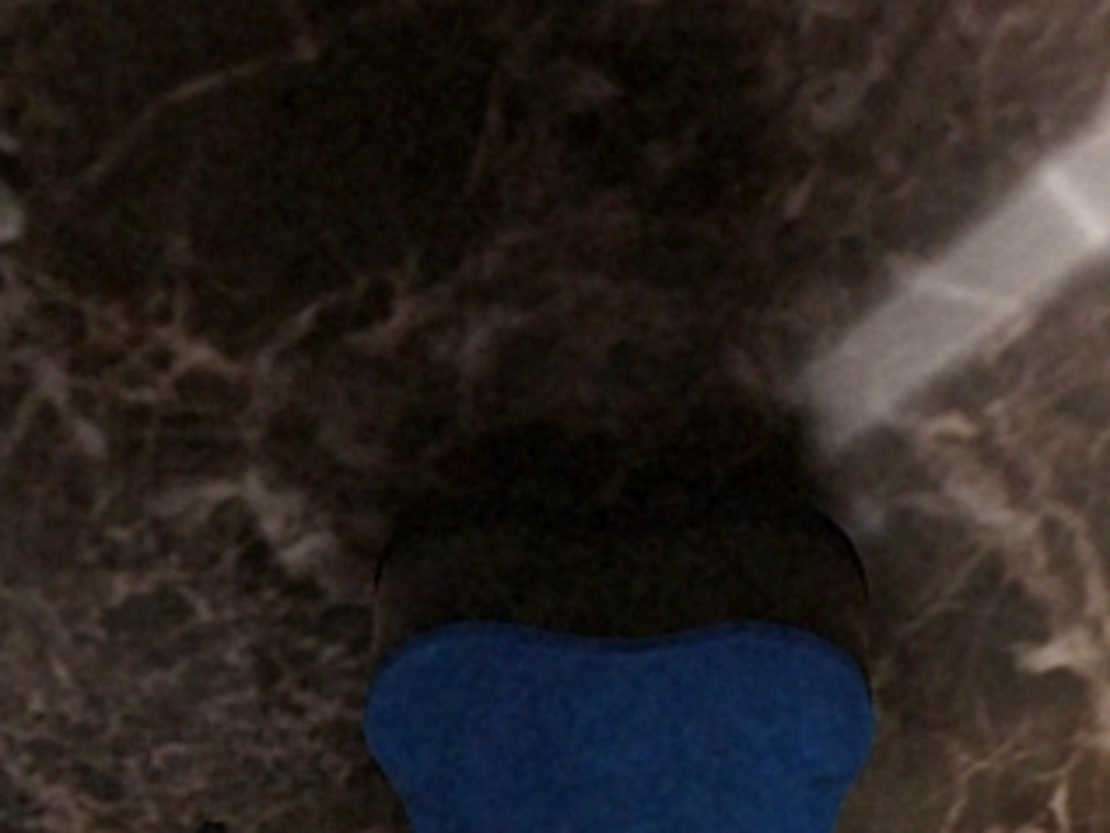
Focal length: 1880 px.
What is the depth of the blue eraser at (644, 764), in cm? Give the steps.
Physical span: about 3.8 cm
Endpoints: (379, 764), (861, 764)
Span in pixels = 861 - 379 = 482 px
Distance = focal length * physical span / span in pixels = 1880 * 3.8 / 482 = 14.8 cm
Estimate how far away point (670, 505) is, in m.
0.15
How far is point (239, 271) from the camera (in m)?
0.14
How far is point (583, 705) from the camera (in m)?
0.14
